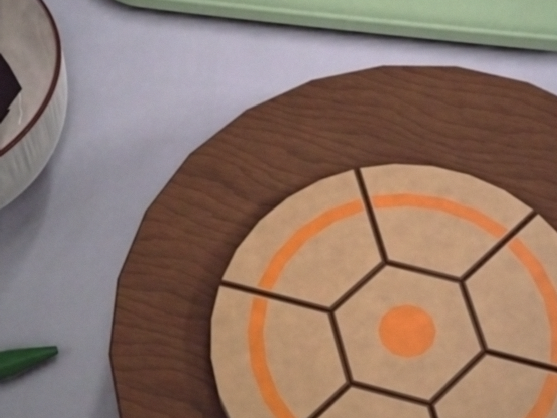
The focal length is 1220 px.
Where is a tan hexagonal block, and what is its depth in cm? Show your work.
Position in the image: (421, 335)
Opposite edges: (331, 312), (482, 354)
Size in the image = √((482 - 331)² + (354 - 312)²) = 157 px
True size ≈ 5.0 cm
Depth = focal length × true size / size in the image = 1220 × 5.0 / 157 = 38.9 cm
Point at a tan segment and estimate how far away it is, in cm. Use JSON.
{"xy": [290, 254], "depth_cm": 40.4}
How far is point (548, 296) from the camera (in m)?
0.395
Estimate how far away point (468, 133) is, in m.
0.439
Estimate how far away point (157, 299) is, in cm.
40.5
